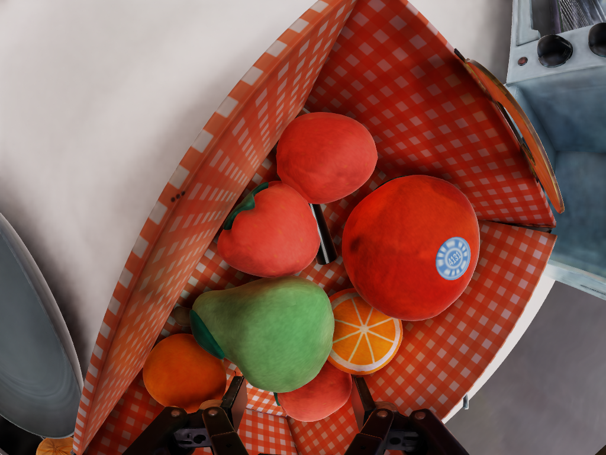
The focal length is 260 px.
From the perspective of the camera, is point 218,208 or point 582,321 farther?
point 582,321

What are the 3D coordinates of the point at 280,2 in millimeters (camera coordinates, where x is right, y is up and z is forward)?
(-16, 160, 139)

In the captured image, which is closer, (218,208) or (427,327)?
(218,208)

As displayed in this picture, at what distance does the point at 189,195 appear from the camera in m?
0.064

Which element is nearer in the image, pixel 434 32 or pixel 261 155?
pixel 434 32

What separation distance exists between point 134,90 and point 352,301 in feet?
0.635

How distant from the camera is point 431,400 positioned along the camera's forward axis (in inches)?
4.89

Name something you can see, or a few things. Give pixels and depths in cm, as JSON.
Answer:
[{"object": "red plush fruit", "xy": [259, 246], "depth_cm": 11.2}, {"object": "green plush fruit", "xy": [242, 323], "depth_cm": 11.1}]

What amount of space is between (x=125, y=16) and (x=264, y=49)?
0.361ft

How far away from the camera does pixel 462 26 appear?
17.9cm

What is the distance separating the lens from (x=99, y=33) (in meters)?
0.110

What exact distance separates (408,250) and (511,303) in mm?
85

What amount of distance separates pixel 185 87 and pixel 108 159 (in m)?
0.068

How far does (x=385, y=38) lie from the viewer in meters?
0.082

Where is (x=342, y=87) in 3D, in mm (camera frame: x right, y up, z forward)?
(20, 71, 120)

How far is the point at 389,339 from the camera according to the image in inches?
5.66

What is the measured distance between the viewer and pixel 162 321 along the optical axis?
13.6 cm

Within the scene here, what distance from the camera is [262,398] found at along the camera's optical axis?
177 mm
